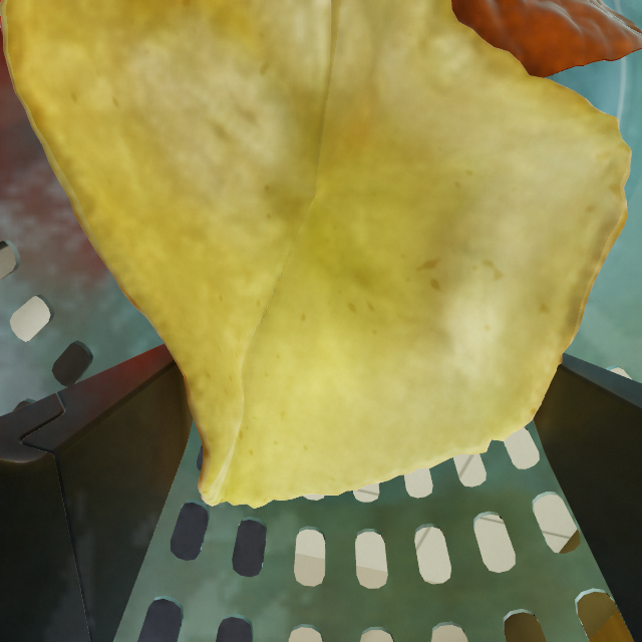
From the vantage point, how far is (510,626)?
108.2 centimetres

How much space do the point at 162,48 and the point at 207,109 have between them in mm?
13

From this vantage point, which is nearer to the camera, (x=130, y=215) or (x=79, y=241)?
(x=130, y=215)

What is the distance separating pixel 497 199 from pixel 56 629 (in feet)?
0.317

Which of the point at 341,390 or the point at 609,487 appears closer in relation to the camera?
the point at 609,487

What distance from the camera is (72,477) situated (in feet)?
0.206

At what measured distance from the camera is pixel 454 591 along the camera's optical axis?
6.16 inches

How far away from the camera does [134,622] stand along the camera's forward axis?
0.137 metres

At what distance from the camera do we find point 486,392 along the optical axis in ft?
0.372

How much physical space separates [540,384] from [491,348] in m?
0.013

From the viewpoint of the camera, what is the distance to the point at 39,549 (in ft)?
0.189

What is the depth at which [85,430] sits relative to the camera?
0.065 metres

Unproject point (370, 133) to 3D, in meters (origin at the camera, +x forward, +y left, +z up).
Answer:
(0.111, -0.010, 0.038)

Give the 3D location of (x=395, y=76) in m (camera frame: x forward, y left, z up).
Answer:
(0.105, -0.014, 0.047)

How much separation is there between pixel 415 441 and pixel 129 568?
0.202ft

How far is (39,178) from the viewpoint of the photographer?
0.567 ft

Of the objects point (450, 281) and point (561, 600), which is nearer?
point (450, 281)

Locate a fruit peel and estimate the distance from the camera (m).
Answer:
(340, 245), 0.118 m
